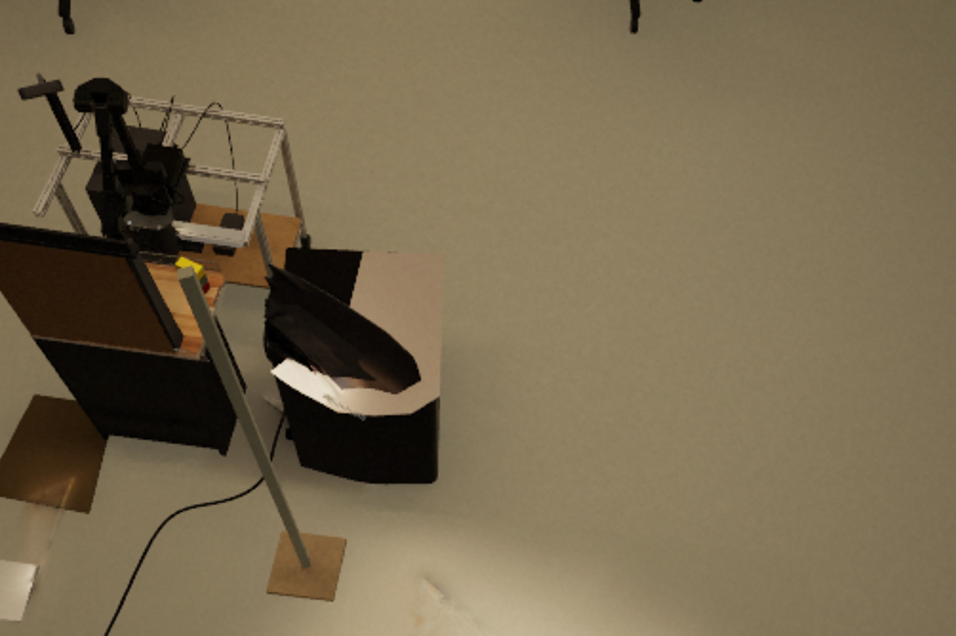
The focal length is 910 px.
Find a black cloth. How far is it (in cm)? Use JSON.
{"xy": [311, 313], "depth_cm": 227.5}
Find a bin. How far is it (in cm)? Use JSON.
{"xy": [366, 437], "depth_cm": 240.8}
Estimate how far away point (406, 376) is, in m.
2.235
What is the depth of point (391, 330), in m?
2.309
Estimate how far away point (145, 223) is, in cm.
228.9
